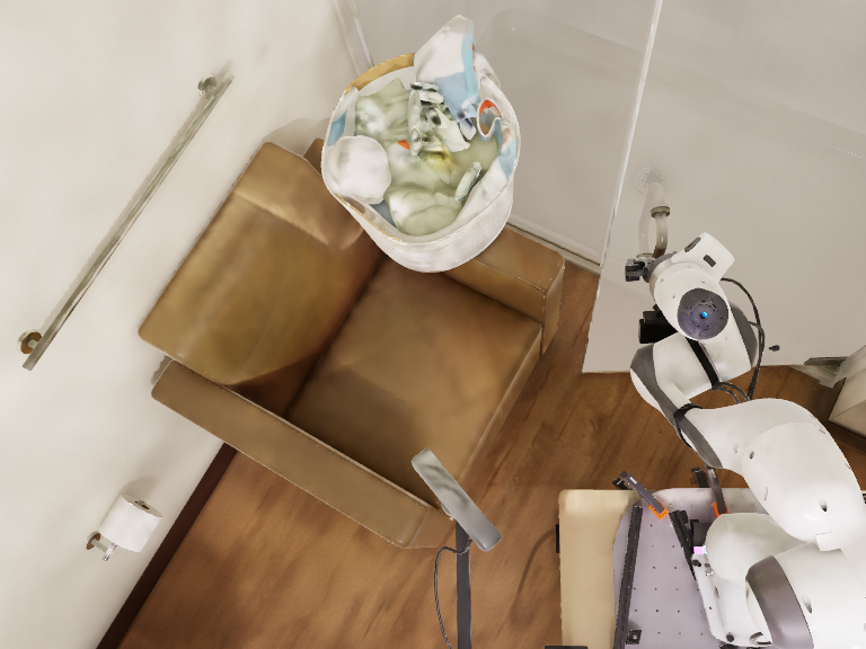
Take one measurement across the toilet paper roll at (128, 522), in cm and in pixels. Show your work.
Physical span ≈ 11.5 cm
Opposite edges: (110, 511), (149, 535)
Span in the image = √((149 − 110)² + (535 − 511)²) = 46 px
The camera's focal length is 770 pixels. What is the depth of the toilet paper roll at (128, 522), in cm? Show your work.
Depth = focal length × physical span ÷ span in the image = 770 × 11.5 ÷ 46 = 192.5 cm
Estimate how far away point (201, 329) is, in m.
1.720
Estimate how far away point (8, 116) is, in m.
1.198
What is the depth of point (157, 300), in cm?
174.1
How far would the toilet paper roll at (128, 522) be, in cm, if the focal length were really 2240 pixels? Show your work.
Depth = focal length × physical span ÷ span in the image = 2240 × 11.5 ÷ 46 = 560.0 cm
